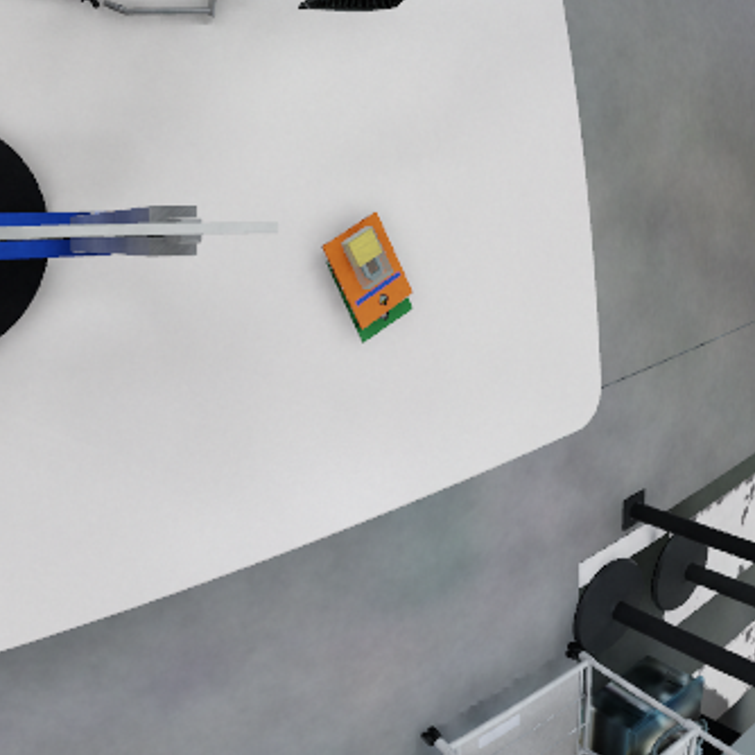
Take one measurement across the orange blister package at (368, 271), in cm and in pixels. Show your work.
True size ≈ 7.3 cm
Opposite edges: (348, 228), (388, 311)
Size in pixels = √((388 - 348)² + (311 - 228)²) = 92 px
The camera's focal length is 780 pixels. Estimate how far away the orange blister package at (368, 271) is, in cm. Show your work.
Distance from the camera = focal length · true size / size in pixels = 780 · 7.3 / 92 = 61.9 cm
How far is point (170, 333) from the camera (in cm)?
53.2
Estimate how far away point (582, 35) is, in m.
1.78
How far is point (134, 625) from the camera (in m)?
1.40
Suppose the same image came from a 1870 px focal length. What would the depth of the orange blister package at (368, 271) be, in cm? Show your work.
Distance from the camera = focal length · true size / size in pixels = 1870 · 7.3 / 92 = 148.4 cm
